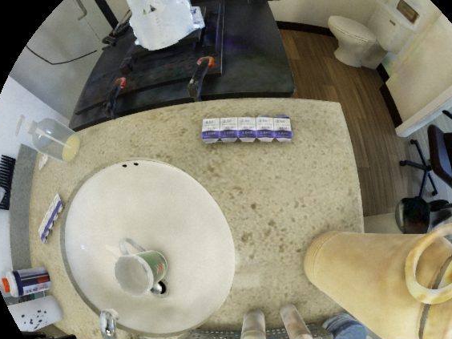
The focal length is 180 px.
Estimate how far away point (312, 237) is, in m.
0.27
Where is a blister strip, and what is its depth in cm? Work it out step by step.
Location: (243, 132)
Edges: (201, 129), (291, 129)
Span in the image = 291 - 201 = 90 px
Real span: about 14.6 cm
Distance from the camera = focal length * real span / span in the image = 180 * 14.6 / 90 = 29.2 cm
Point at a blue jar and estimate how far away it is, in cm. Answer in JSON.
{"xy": [350, 332], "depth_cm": 18.5}
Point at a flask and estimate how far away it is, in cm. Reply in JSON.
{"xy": [412, 292], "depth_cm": 5.5}
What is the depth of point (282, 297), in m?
0.25
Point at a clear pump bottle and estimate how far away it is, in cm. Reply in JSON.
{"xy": [58, 138], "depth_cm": 22.2}
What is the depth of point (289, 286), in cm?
25.2
